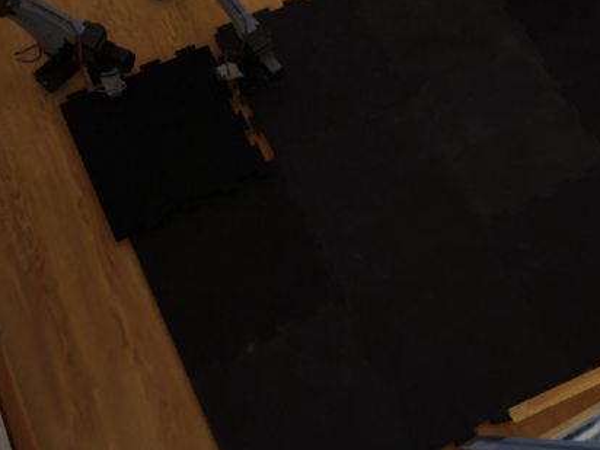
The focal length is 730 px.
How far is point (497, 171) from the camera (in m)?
2.292
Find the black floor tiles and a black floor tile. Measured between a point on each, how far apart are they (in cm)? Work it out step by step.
Black floor tiles: at (354, 181), depth ≈ 223.5 cm
Black floor tile: at (179, 159), depth ≈ 218.8 cm
Offset across the image ≈ 52.9 cm
Depth offset = 223.5 − 218.8 = 4.7 cm
Straight-line distance = √(offset across the image² + depth offset²) = √(52.9² + 4.7²) = 53.1 cm
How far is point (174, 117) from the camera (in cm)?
223.7
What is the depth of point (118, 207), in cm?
211.9
